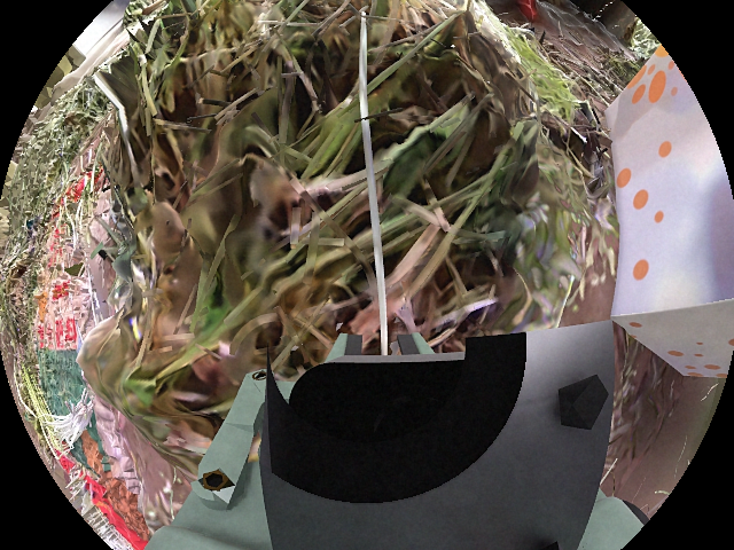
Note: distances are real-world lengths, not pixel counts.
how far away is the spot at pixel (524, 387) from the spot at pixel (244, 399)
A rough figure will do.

around 0.07m

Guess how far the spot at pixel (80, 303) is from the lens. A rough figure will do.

around 0.27m

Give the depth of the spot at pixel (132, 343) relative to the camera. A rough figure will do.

around 0.13m

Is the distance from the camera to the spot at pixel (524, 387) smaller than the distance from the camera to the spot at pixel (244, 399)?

yes

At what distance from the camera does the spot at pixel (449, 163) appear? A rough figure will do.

around 0.17m

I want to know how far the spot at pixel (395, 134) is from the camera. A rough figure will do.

around 0.13m

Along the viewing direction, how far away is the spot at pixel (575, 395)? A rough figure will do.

around 0.01m

